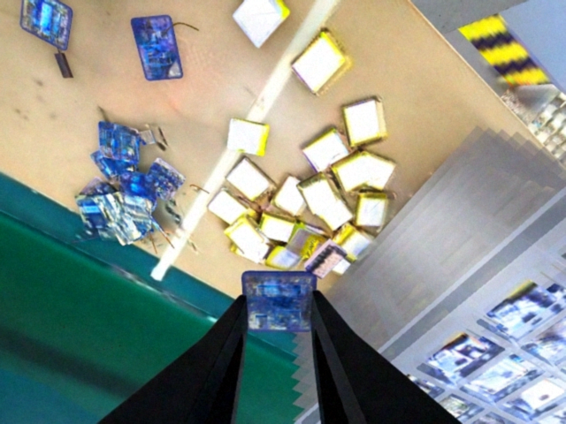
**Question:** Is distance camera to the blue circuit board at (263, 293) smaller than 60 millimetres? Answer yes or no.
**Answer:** no

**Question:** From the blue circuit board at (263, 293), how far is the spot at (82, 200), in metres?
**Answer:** 0.224 metres

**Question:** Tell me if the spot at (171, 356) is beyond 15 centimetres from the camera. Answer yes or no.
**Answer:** yes

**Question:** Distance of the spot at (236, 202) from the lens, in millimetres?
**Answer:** 239 millimetres

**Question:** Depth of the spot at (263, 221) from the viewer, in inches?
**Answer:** 9.7 inches

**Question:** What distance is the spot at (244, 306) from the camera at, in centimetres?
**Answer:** 9.9 centimetres

